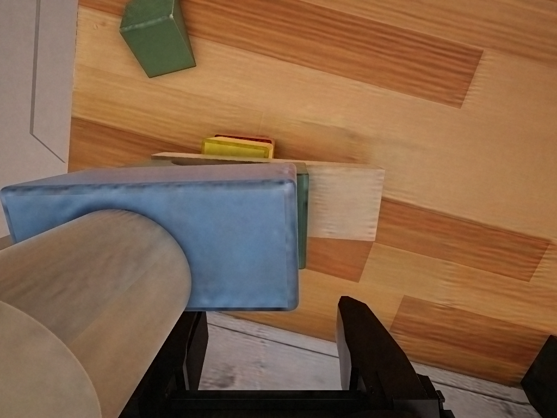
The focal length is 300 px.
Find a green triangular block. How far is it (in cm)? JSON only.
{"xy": [158, 37], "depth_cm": 15.8}
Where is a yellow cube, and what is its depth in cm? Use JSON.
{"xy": [216, 143], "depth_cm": 12.8}
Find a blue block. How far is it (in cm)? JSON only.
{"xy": [229, 252], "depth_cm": 6.0}
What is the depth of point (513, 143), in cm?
17.7
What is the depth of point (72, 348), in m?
0.032
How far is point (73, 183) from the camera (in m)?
0.061
